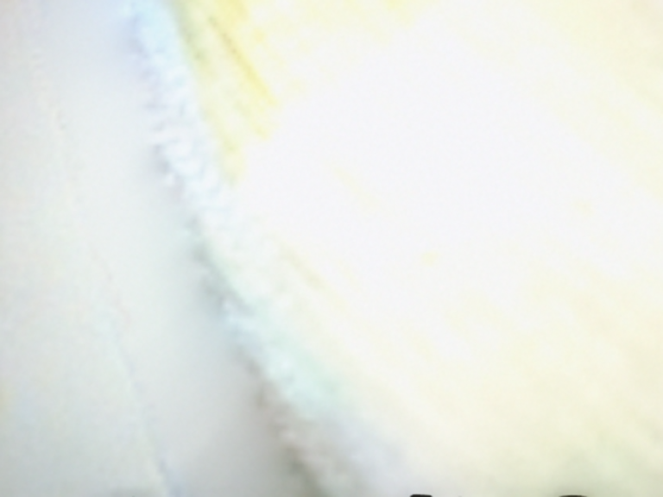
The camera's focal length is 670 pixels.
1. If I'm looking through this camera, how far away is the surface at column 343, row 365?
~104 millimeters
2. Using depth, how far is the surface at column 650, row 59 from the surface at column 173, row 315?
~87 millimeters
3. How far away does the surface at column 516, row 410 sit from the point where this was shot?
~100 millimeters
4. Camera distance of the surface at column 173, row 315?
~109 millimeters
5. Estimate the camera's range to the surface at column 639, row 131.
~105 millimeters
6. I'd like the distance from the camera to the surface at column 117, row 221.
~113 millimeters
